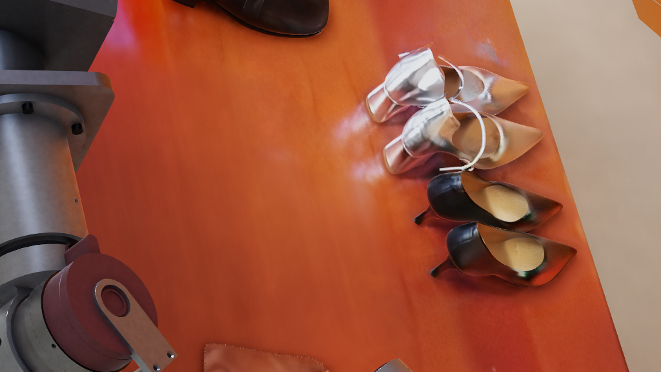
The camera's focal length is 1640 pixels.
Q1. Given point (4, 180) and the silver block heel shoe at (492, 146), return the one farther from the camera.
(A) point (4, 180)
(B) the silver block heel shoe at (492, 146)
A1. B

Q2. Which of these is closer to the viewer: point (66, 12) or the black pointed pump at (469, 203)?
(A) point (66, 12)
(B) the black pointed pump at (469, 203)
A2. A

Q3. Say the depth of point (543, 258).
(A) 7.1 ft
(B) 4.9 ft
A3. A

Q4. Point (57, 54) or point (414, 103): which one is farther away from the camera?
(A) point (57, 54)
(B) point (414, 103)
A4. B

